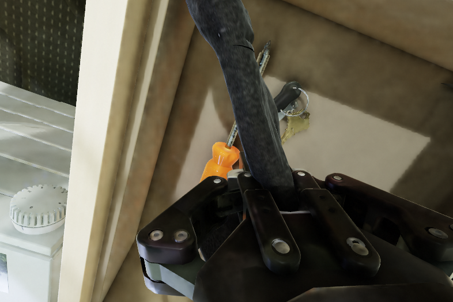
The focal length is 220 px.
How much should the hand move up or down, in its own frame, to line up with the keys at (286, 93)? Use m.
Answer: Up 0.047 meters.
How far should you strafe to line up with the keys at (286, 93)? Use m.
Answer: Right 0.032 meters.
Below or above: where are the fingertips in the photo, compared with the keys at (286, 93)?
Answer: Below.
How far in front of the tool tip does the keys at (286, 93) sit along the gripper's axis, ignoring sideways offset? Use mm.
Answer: 51 millimeters.
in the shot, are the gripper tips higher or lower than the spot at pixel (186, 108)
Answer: Lower.
